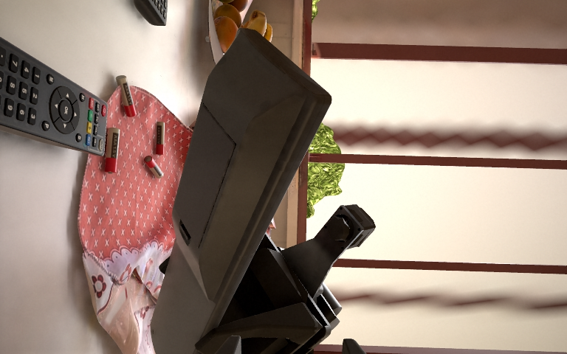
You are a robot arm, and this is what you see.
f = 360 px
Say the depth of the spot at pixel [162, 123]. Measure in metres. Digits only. 0.470
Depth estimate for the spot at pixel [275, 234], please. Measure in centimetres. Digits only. 130.4
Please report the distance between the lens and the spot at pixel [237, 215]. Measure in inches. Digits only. 5.4
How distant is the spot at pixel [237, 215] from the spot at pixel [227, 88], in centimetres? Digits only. 4.8
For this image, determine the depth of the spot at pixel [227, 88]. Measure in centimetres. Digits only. 11.9
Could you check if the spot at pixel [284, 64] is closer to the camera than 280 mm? yes
